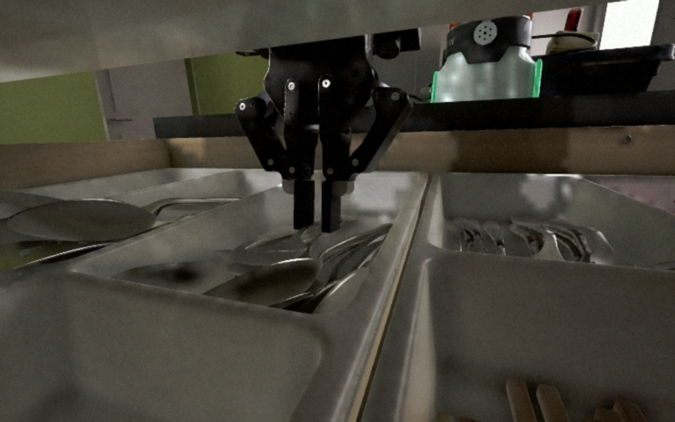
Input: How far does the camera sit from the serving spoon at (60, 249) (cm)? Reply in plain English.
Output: Looking through the camera, the serving spoon at (60, 249) is about 12.4 cm away.
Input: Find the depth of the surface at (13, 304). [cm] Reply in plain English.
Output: The camera depth at the surface at (13, 304) is 10.3 cm.
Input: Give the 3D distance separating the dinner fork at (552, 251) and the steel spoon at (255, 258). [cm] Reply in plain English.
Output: Between the dinner fork at (552, 251) and the steel spoon at (255, 258), the distance is 16.7 cm.
